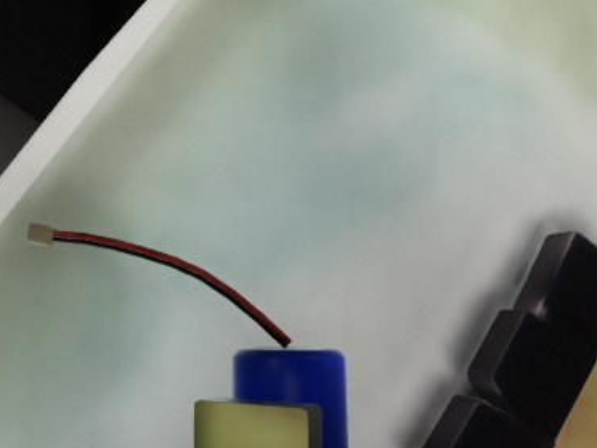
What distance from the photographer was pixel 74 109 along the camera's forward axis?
153mm

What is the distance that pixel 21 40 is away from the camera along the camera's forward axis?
0.412m

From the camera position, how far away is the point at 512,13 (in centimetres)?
19.7

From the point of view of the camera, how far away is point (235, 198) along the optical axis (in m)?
0.163

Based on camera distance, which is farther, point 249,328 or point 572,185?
point 572,185

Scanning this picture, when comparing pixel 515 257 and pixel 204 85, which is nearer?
pixel 204 85

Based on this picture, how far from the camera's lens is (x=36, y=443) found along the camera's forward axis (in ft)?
0.461

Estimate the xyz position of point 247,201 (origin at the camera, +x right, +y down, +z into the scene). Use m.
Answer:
(-0.013, -0.006, 0.164)

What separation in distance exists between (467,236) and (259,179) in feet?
0.196

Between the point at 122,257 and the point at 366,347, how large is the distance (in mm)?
66

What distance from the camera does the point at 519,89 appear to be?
19.5 cm

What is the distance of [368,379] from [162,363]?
0.053 meters

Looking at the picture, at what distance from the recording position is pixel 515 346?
171 millimetres

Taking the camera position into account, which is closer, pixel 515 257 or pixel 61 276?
pixel 61 276

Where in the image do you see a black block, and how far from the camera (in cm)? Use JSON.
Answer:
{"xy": [575, 312], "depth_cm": 17.8}

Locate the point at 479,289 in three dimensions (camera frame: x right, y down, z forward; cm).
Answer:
(4.8, 1.8, 18.2)

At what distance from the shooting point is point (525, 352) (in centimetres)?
17.2

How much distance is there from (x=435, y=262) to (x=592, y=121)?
0.067 m
